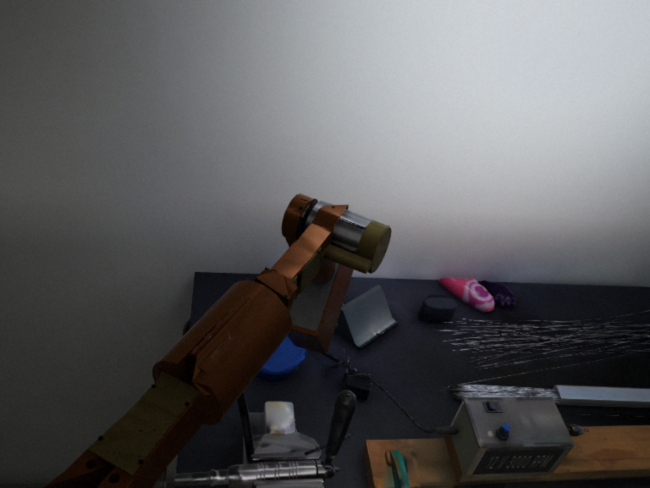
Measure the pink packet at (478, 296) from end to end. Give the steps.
Actual span ≈ 9.0 cm
Endpoints: (451, 277), (494, 307)
Span in pixels = sqrt((494 - 451)^2 + (307 - 277)^2) = 52 px
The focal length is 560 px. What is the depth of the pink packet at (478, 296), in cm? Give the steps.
Distance = focal length * actual span / span in pixels = 560 * 9.0 / 52 = 96.9 cm
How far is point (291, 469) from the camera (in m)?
0.628
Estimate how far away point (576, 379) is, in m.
0.899
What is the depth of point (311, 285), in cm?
65.6
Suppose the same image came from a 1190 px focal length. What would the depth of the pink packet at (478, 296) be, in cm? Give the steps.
Distance = focal length * actual span / span in pixels = 1190 * 9.0 / 52 = 206.0 cm
